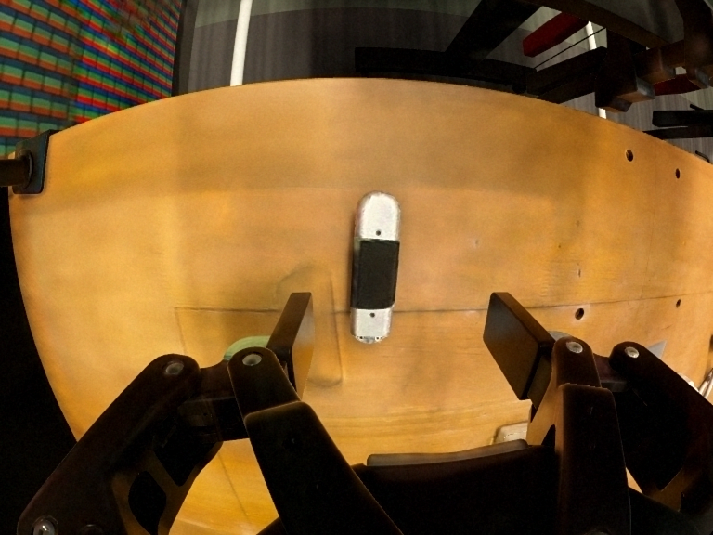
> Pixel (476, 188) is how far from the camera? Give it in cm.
17.7 centimeters
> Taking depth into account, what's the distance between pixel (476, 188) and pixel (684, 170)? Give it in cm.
23.8 centimeters
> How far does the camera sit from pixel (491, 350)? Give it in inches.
4.2 inches
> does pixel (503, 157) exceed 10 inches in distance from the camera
no
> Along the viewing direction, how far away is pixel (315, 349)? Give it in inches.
7.9 inches
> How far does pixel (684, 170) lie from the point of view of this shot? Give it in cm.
16.9 centimeters
